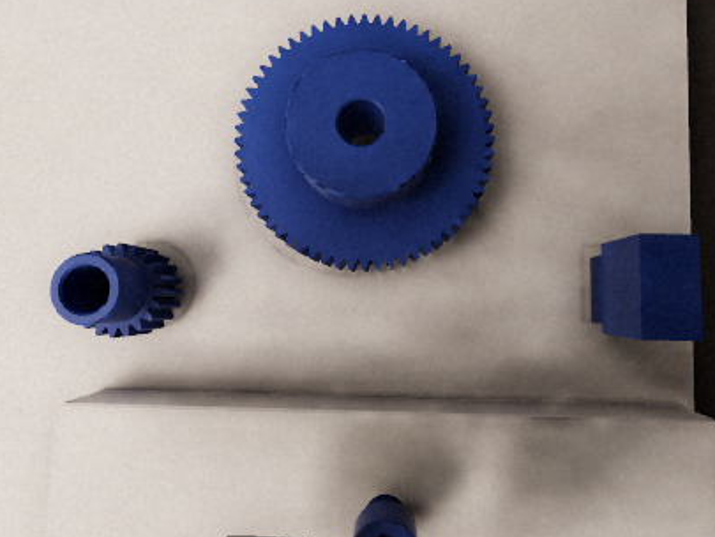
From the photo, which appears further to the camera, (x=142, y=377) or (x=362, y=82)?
(x=142, y=377)

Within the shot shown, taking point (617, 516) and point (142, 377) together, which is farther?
point (142, 377)

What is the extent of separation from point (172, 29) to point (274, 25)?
2.8cm

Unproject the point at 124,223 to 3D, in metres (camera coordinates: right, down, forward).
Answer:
(-0.061, -0.012, 0.119)

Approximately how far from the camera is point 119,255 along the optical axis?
0.353ft

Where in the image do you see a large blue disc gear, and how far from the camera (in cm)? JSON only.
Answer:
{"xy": [359, 188], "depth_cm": 9.4}

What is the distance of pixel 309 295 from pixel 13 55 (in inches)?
4.11

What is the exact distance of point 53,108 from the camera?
0.12 meters

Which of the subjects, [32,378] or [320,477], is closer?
[320,477]

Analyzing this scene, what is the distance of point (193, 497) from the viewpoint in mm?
99

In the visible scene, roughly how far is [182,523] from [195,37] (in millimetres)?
121

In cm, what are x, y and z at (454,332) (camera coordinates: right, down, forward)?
(2.6, 1.7, 11.0)

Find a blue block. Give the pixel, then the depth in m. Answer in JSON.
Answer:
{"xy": [654, 306], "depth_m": 0.082}

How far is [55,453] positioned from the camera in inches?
4.01

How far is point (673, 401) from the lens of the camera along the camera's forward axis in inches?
4.10

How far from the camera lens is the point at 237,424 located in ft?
0.33

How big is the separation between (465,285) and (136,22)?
11.4cm

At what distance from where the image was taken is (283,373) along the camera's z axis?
113 mm

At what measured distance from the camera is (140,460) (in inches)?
3.94
